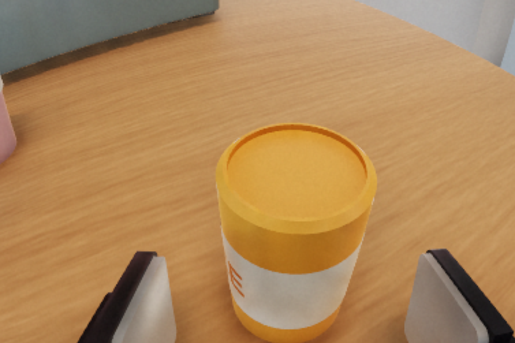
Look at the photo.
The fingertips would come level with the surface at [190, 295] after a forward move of 1 inch.
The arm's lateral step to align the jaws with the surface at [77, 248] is 4 inches left.
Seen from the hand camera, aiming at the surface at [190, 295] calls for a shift down.
